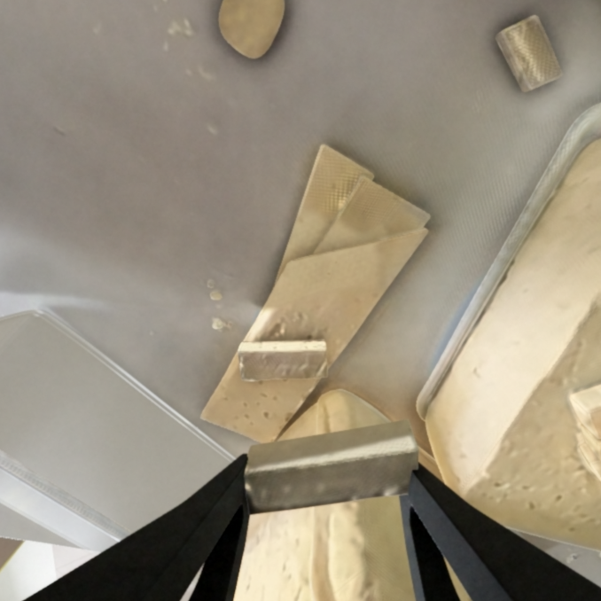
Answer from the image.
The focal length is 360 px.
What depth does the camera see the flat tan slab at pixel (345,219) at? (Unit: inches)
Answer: 7.4 in
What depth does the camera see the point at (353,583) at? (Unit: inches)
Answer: 4.4 in
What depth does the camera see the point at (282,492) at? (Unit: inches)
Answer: 3.8 in
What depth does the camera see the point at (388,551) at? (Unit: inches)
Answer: 5.0 in
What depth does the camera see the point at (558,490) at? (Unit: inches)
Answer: 5.5 in
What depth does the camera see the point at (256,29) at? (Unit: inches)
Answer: 6.3 in
